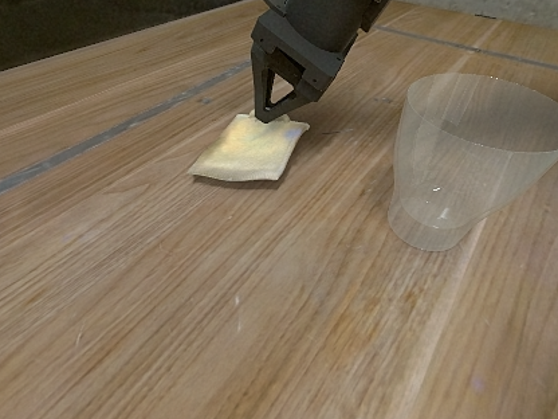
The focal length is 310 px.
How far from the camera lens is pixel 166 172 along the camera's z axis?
0.293m

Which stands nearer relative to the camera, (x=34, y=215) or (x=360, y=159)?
(x=34, y=215)

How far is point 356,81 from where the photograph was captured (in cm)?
43.4

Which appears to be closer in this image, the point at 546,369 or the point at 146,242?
the point at 546,369

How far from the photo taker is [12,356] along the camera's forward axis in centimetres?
18.1

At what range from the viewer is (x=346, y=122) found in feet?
1.175

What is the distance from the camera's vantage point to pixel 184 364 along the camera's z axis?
179 millimetres

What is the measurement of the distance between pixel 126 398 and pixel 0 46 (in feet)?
1.717

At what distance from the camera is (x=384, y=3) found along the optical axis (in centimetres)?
19.9

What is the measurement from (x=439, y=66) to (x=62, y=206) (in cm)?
53.3

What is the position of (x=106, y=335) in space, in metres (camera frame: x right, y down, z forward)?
(-0.106, 0.077, 0.190)

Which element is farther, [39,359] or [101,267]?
[101,267]

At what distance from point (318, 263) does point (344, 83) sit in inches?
11.91

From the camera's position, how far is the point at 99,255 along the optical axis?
0.750ft

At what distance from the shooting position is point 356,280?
218 mm

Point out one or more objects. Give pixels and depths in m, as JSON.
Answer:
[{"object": "clear cup", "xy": [450, 176], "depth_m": 0.169}, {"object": "yellow cloth", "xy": [248, 144], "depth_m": 0.292}]

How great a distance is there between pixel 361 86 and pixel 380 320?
1.096ft

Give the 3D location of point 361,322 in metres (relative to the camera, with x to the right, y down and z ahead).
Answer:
(0.053, 0.072, 0.197)
